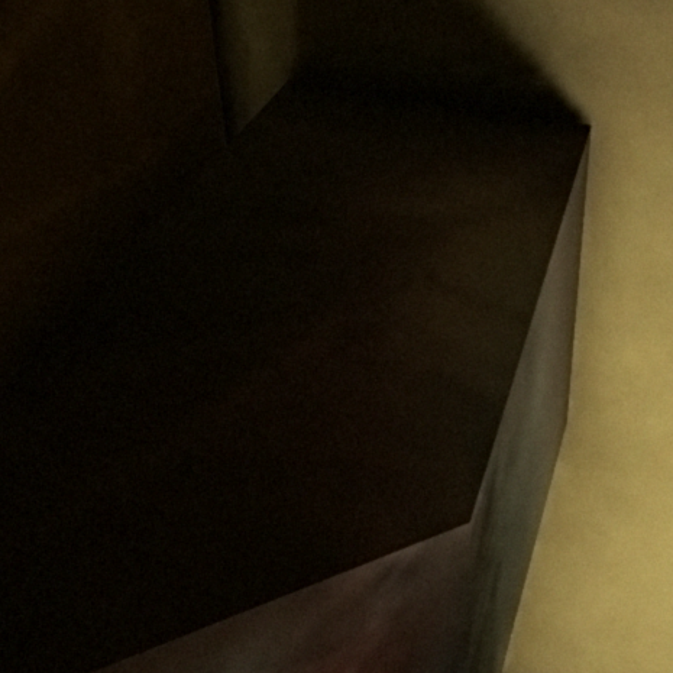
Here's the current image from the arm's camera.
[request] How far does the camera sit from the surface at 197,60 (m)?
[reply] around 0.203 m
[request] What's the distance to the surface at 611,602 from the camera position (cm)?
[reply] around 27.5 cm
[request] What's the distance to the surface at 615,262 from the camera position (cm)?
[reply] around 21.7 cm
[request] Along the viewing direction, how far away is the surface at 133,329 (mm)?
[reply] around 153 mm
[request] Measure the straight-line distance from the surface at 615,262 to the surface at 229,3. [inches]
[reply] around 2.7 in
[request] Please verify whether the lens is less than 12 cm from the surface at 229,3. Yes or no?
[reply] no
